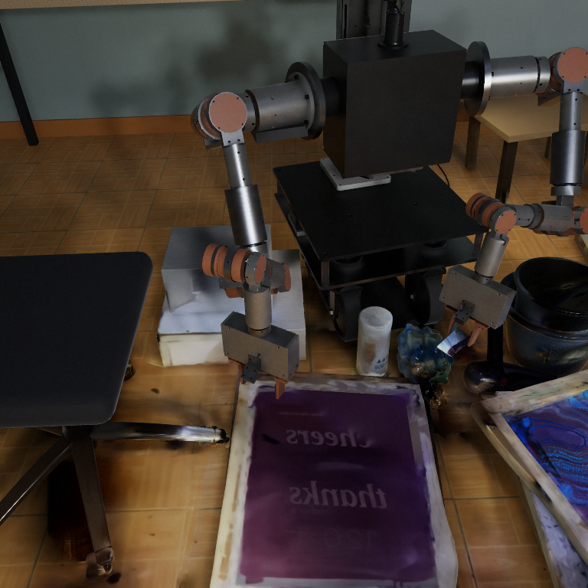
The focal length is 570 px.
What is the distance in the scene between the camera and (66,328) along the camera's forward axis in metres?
1.086

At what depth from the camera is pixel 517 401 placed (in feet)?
4.519

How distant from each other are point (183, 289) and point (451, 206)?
78.4 centimetres

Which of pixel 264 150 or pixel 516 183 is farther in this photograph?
pixel 264 150

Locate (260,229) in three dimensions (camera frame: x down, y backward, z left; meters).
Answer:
(-0.140, -1.241, 0.072)

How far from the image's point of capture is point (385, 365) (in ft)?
5.275

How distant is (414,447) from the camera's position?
138.7 cm

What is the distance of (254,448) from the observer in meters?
1.398

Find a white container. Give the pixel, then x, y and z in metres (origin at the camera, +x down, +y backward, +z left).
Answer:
(376, 364), at (0.195, -1.584, -0.227)

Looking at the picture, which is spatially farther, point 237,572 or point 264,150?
point 264,150

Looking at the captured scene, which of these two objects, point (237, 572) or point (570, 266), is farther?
point (570, 266)

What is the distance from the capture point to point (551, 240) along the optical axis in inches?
84.16

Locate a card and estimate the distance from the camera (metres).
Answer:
[455, 346], 1.305 metres

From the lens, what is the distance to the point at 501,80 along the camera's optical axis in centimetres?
138.1

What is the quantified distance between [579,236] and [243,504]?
5.076ft

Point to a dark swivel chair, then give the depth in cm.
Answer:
(93, 327), 108.7 cm

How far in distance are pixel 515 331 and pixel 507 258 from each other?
1.784ft

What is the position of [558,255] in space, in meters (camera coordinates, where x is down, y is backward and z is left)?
(-0.139, -2.062, -0.949)

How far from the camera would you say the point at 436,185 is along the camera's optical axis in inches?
66.61

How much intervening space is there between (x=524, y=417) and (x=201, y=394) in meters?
0.838
